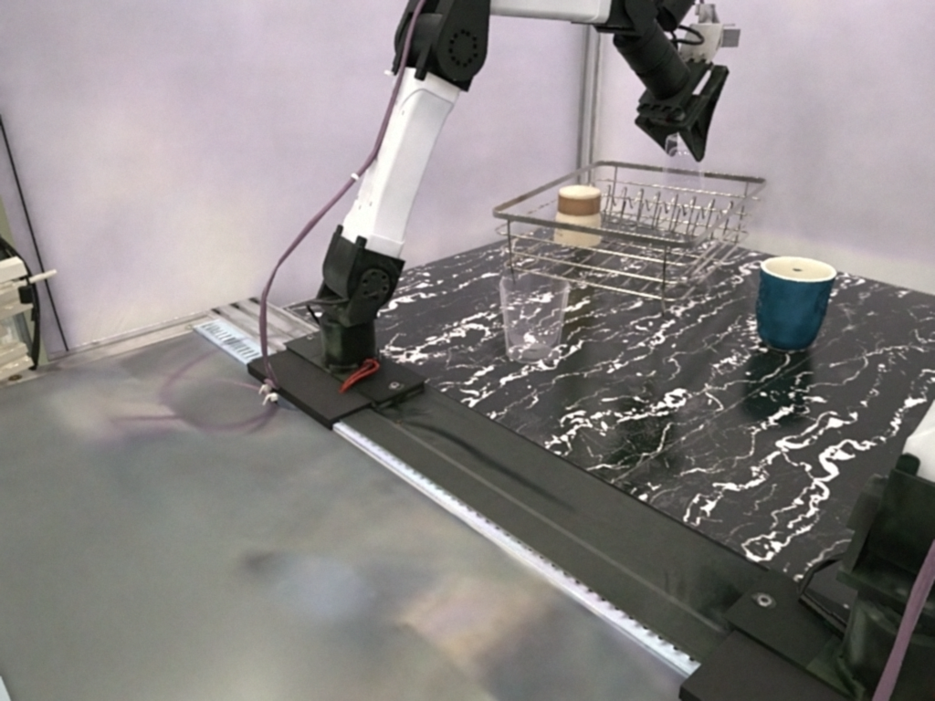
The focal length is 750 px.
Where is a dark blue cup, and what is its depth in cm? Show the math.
Pixel: (786, 329)
Edges: (788, 351), (799, 257)
Apparent size = √((799 - 788)² + (351 - 257)²) = 95 px
Actual size ≈ 12.1 cm
Depth = focal length × actual size / apparent size = 750 × 12.1 / 95 = 95.5 cm
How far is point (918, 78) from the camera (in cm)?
106.6
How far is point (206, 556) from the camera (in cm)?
61.2
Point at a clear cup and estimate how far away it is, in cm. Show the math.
Pixel: (682, 163)
Edges: (664, 162), (702, 166)
Apparent size = √((702 - 664)² + (166 - 162)²) = 38 px
Actual size ≈ 5.4 cm
Depth = focal length × actual size / apparent size = 750 × 5.4 / 38 = 106.6 cm
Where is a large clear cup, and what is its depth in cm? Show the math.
Pixel: (526, 309)
Edges: (534, 272), (534, 363)
Apparent size = 363 - 272 = 91 px
Actual size ≈ 11.6 cm
Depth = focal length × actual size / apparent size = 750 × 11.6 / 91 = 95.6 cm
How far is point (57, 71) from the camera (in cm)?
86.9
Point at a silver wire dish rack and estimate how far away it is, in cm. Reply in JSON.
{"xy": [612, 234], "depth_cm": 100.3}
